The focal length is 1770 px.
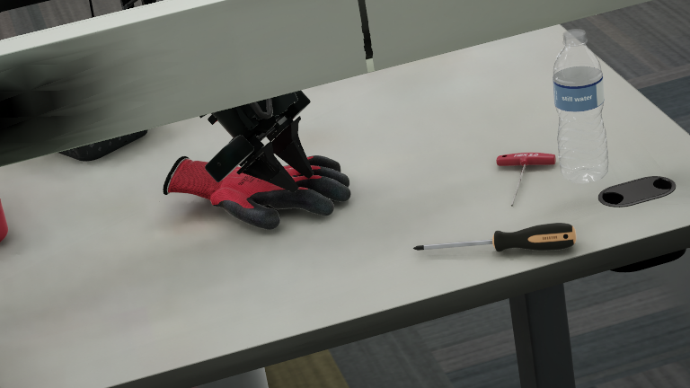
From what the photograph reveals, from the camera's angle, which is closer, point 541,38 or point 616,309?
point 541,38

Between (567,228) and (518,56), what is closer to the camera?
(567,228)

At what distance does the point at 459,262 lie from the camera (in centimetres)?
214.1

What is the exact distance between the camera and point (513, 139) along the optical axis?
242.6 cm

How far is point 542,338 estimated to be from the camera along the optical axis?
8.425 ft

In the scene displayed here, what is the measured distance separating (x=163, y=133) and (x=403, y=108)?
1.187 ft

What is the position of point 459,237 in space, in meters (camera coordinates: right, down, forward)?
(0.142, 0.054, 2.198)

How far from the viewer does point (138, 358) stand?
6.747 feet

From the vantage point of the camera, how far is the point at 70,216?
2.431m

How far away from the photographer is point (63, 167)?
258.2 centimetres

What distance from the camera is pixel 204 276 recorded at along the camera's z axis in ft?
7.261

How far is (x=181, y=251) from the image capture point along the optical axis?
2282mm

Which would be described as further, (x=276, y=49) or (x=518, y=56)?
(x=518, y=56)

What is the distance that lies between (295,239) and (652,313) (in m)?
1.309

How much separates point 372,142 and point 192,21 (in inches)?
26.47

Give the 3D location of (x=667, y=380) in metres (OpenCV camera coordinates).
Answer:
(0.579, 0.335, 3.177)

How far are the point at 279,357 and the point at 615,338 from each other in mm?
1405

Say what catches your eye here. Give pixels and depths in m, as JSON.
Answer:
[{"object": "clear water bottle", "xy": [570, 85], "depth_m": 2.204}]
